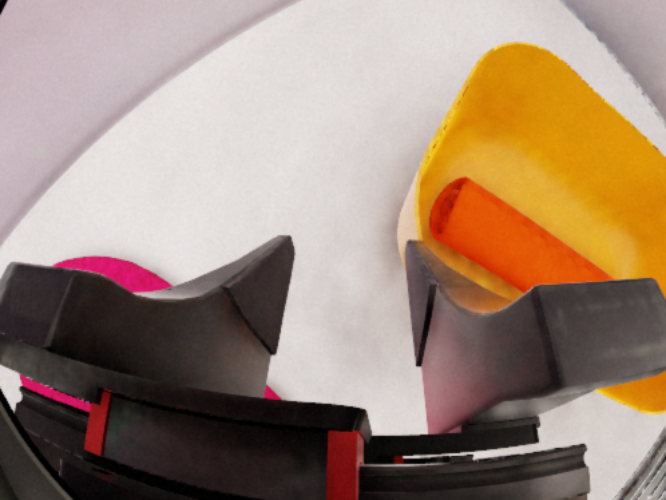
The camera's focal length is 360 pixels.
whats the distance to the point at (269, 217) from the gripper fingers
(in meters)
0.172

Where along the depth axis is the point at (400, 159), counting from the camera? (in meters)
0.328

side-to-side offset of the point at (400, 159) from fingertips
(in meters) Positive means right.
+0.032

